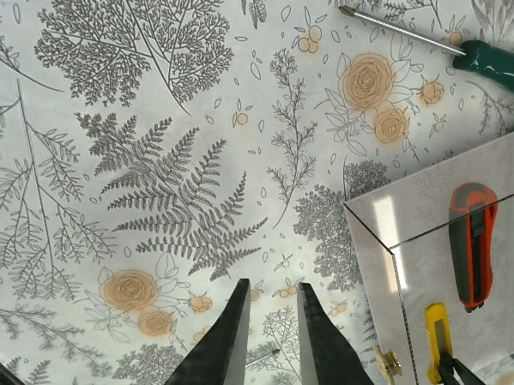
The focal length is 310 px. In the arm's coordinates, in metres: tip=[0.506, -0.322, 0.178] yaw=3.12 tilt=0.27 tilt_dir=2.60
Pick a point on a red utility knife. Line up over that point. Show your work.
Red utility knife: at (476, 249)
Going straight down, the gripper lands at: (247, 216)
Error right in the image ≈ 0.212 m
Error up in the image ≈ -0.052 m
Image right, in the arm's axes = (cos(yaw), sin(yaw)) = (cos(3.12), sin(3.12)) = (-1.000, 0.022)
Image up, in the arm's axes = (-sin(yaw), cos(yaw)) = (-0.022, -1.000)
Move = error right × image right + error up × image up = 0.212 × (-1.000, 0.022) + (-0.052) × (-0.022, -1.000) = (-0.211, 0.057) m
New position = tip + move = (0.506, -0.322) + (-0.211, 0.057) = (0.295, -0.265) m
Length of the move = √((-0.211)² + 0.057²) = 0.219 m
Lined up before moving (within 0.02 m)? 0.219 ≥ 0.02, so no
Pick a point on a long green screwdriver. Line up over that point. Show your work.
Long green screwdriver: at (496, 61)
Going straight down, the gripper lands at: (247, 216)
Error right in the image ≈ 0.175 m
Error up in the image ≈ 0.113 m
Image right, in the arm's axes = (cos(yaw), sin(yaw)) = (cos(3.12), sin(3.12)) = (-1.000, 0.022)
Image up, in the arm's axes = (-sin(yaw), cos(yaw)) = (-0.022, -1.000)
Move = error right × image right + error up × image up = 0.175 × (-1.000, 0.022) + 0.113 × (-0.022, -1.000) = (-0.177, -0.109) m
New position = tip + move = (0.506, -0.322) + (-0.177, -0.109) = (0.329, -0.431) m
Length of the move = √((-0.177)² + (-0.109)²) = 0.208 m
Lined up before moving (within 0.02 m)? 0.208 ≥ 0.02, so no
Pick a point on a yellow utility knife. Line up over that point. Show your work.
Yellow utility knife: at (438, 315)
Going straight down, the gripper lands at: (247, 216)
Error right in the image ≈ 0.191 m
Error up in the image ≈ -0.132 m
Image right, in the arm's axes = (cos(yaw), sin(yaw)) = (cos(3.12), sin(3.12)) = (-1.000, 0.022)
Image up, in the arm's axes = (-sin(yaw), cos(yaw)) = (-0.022, -1.000)
Move = error right × image right + error up × image up = 0.191 × (-1.000, 0.022) + (-0.132) × (-0.022, -1.000) = (-0.188, 0.136) m
New position = tip + move = (0.506, -0.322) + (-0.188, 0.136) = (0.318, -0.186) m
Length of the move = √((-0.188)² + 0.136²) = 0.232 m
Lined up before moving (within 0.02 m)? 0.232 ≥ 0.02, so no
